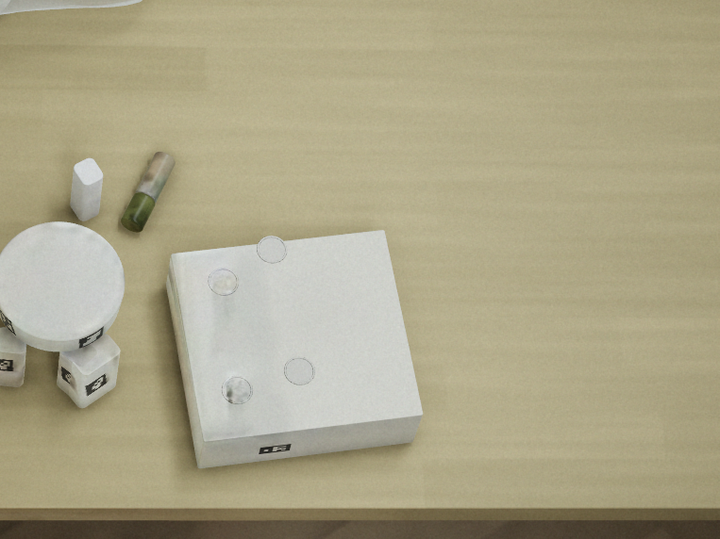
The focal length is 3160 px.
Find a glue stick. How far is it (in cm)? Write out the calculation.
Position in the image: (153, 178)
Edge pixels: (129, 229), (167, 153)
Span in the image = √((167 - 129)² + (229 - 153)²) = 85 px
Physical span ≈ 7.3 cm
Distance from the camera = focal length · physical span / span in the image = 3160 · 7.3 / 85 = 271.4 cm
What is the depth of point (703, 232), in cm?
264.7
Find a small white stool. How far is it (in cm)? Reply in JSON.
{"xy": [46, 306], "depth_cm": 246.1}
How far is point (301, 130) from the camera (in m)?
2.656
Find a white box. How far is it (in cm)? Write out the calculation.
Position in the image: (259, 315)
Edge pixels: (180, 366), (404, 328)
Span in the image = √((404 - 180)² + (366 - 328)²) = 227 px
Physical span ≈ 18.1 cm
Distance from the camera = focal length · physical span / span in the image = 3160 · 18.1 / 227 = 252.0 cm
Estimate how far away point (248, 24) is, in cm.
269.8
